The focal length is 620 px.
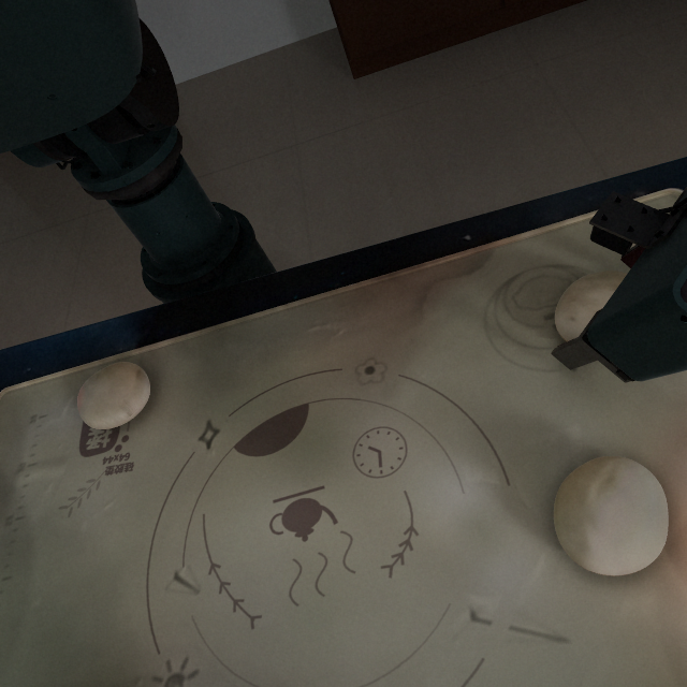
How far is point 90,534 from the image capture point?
477 mm

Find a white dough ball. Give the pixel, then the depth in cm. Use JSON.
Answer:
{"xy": [121, 397], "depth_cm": 51.0}

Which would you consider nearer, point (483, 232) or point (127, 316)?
point (483, 232)

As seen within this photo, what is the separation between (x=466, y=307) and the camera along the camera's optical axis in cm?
49.4

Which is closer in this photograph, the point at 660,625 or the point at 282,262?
the point at 660,625

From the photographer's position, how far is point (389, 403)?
46.4 cm

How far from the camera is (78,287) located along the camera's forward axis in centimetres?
199.1

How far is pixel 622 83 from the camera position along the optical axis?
1.770 metres

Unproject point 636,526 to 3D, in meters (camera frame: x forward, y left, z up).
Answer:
(0.335, -0.158, -0.099)

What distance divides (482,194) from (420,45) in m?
0.773

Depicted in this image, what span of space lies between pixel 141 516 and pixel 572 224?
414 millimetres

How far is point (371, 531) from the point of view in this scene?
0.411m

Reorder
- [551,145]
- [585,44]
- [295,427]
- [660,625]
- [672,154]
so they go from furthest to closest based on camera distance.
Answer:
[585,44] → [551,145] → [672,154] → [295,427] → [660,625]

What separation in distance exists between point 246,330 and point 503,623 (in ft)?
1.040

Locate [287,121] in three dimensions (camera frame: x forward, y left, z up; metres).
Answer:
(2.182, 0.198, 0.781)

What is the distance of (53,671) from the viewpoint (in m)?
0.422

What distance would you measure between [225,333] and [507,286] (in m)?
0.248

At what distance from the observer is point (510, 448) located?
415 millimetres
